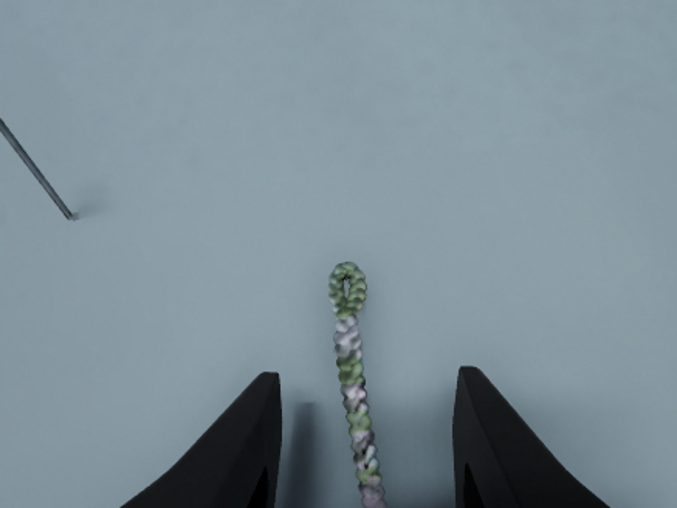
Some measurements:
- Is it the point at 453,279 or the point at 254,482 that's farther from the camera? Tell me briefly.
- It's the point at 453,279.
- Is it the point at 28,92 or the point at 323,343 that's farther from the camera? Tell me briefly.
- It's the point at 28,92.
- camera to the point at 341,254 distance pls
[cm] Tell me briefly.
- Approximately 14.8 cm.
- Guess how far the point at 59,226 is from the lens. [cm] Tell me briefly.
- Approximately 15.2 cm.
- Estimate the real-world distance between the point at 254,482 and the point at 323,343. [cm] Tell me briefly.
- Around 5.1 cm.
- What's the straight distance from the point at 28,92 over to the point at 453,279? [cm] Tell me briefly.
- They're about 11.1 cm apart.
- Camera distance of the point at 367,54? [cm] Tell me briefly.
- 16.4 cm from the camera.
